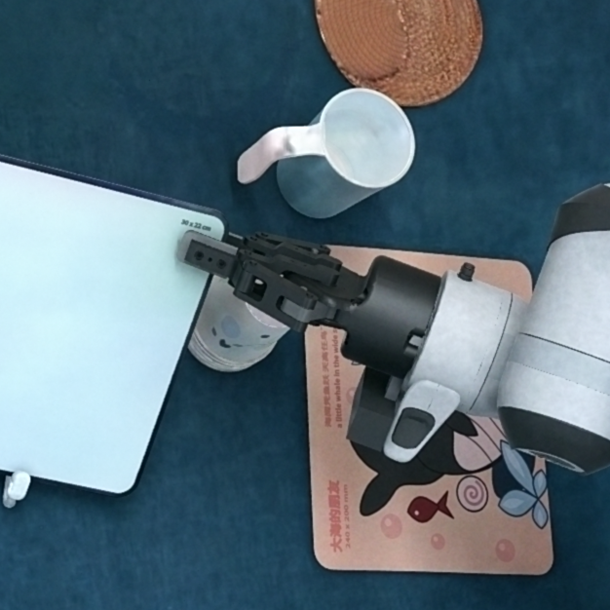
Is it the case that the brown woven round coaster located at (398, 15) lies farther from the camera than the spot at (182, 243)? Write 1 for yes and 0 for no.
1
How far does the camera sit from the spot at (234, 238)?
1.44 metres
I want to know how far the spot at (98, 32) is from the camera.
1.61 metres
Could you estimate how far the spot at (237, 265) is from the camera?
1.41 metres
